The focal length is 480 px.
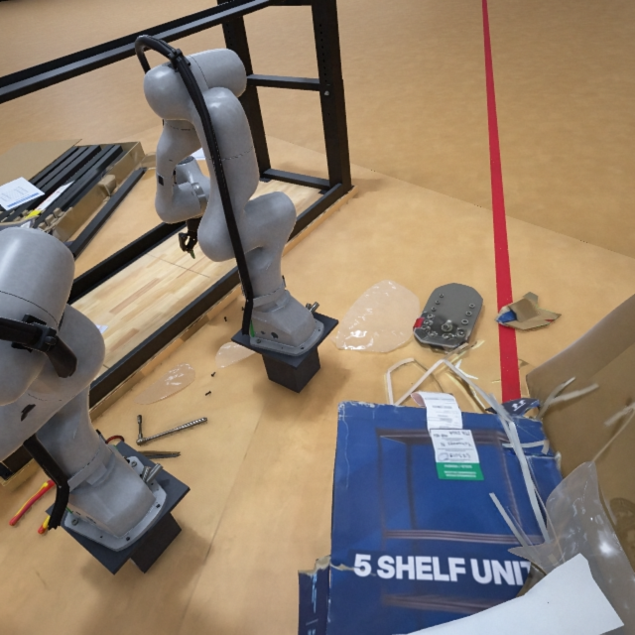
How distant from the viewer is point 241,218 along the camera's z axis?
1.101 m

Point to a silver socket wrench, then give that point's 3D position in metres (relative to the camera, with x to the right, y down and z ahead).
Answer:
(138, 442), at (-0.508, 0.353, 1.367)

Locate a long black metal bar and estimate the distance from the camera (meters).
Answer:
(57, 74), 1.219 meters

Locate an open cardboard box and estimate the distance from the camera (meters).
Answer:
[137, 153], 2.973 meters

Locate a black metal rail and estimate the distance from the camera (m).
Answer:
[93, 227], 2.365 m

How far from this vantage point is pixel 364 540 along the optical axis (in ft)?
3.164

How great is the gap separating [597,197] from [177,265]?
181.0 centimetres

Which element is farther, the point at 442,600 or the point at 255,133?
the point at 255,133

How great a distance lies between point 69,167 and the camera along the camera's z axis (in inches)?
110.15

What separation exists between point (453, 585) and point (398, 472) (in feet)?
0.795

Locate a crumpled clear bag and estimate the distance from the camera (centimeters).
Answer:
(392,319), 160.6 centimeters

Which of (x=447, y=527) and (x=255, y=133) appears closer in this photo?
(x=447, y=527)

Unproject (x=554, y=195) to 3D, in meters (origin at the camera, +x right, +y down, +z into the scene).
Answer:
(1.042, -0.535, 2.120)

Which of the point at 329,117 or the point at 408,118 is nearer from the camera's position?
the point at 329,117

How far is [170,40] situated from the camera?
1445 mm

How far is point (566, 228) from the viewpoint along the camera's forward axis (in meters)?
1.925

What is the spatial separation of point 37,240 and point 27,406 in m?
0.270

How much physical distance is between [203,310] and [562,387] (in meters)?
1.168

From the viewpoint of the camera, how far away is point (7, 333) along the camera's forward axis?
48.9cm

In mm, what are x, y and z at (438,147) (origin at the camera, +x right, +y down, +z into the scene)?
(661, -933, 2641)

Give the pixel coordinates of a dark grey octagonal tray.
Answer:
(441,334)

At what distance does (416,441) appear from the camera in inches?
43.89

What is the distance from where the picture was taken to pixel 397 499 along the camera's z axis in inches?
40.12
